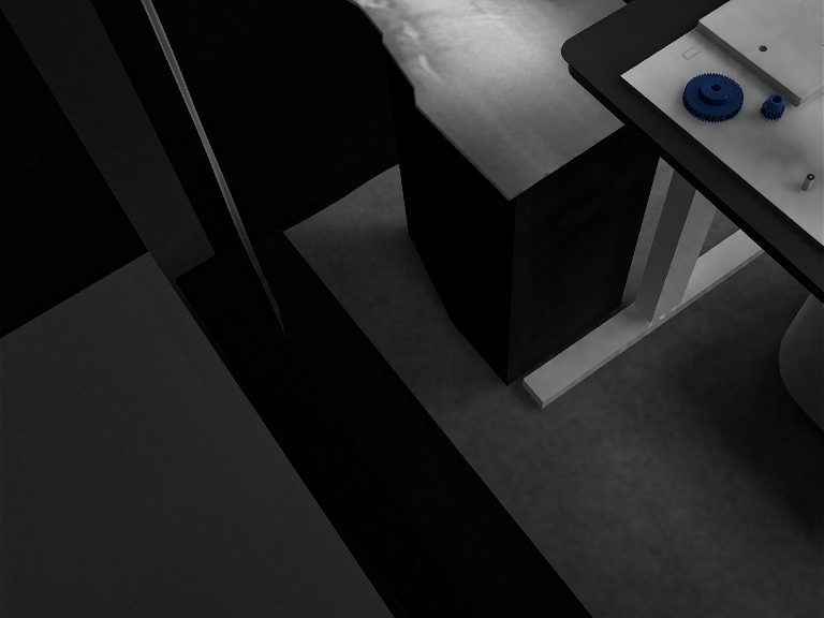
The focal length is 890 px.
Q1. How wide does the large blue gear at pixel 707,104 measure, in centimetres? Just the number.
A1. 6.2

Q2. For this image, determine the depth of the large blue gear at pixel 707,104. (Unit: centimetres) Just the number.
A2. 95.0

